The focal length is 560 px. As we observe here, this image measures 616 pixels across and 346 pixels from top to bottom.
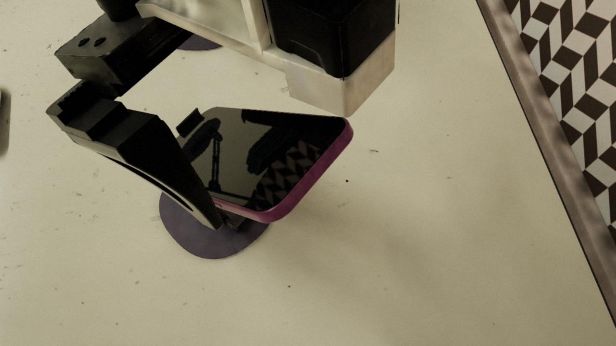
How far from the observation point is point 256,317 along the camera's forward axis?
1.274ft

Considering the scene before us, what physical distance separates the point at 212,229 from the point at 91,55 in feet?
0.734

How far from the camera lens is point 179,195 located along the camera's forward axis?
0.242 metres

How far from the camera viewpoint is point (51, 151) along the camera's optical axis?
1.450 ft

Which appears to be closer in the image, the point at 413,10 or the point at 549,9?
the point at 549,9

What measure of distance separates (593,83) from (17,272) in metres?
0.460

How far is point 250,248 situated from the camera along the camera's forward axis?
0.411 metres

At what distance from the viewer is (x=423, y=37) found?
0.507 metres

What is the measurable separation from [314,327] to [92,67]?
0.795ft

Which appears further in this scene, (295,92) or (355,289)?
(355,289)

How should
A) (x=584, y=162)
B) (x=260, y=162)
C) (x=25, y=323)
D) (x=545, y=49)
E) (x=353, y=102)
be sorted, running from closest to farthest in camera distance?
(x=353, y=102), (x=260, y=162), (x=25, y=323), (x=584, y=162), (x=545, y=49)

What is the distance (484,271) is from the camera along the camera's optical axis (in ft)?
1.342

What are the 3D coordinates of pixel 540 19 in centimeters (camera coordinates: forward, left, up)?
(50.3, -21.0, 13.8)

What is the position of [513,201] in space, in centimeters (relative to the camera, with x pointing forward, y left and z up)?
(43.6, -16.0, -2.2)

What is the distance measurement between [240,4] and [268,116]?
0.140 metres

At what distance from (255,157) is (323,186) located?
13.8cm

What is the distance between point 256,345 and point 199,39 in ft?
0.886

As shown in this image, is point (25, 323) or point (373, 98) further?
point (373, 98)

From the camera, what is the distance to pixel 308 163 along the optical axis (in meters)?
0.274

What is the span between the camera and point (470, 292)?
0.402 metres

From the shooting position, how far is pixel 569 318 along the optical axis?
0.396 meters

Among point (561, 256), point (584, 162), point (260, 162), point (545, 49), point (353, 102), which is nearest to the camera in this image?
point (353, 102)

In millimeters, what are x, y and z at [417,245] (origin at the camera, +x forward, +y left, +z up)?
(417, -82, -54)
